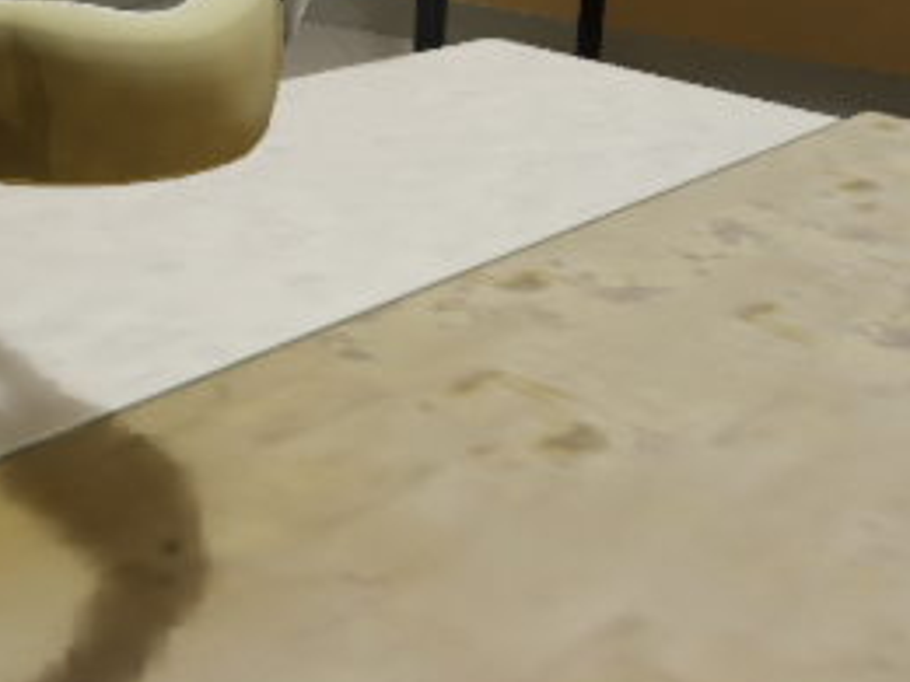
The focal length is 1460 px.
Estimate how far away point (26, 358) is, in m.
0.303
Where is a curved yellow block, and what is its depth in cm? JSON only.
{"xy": [159, 85], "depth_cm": 17.1}
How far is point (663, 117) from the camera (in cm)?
50.3
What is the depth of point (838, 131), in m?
0.508
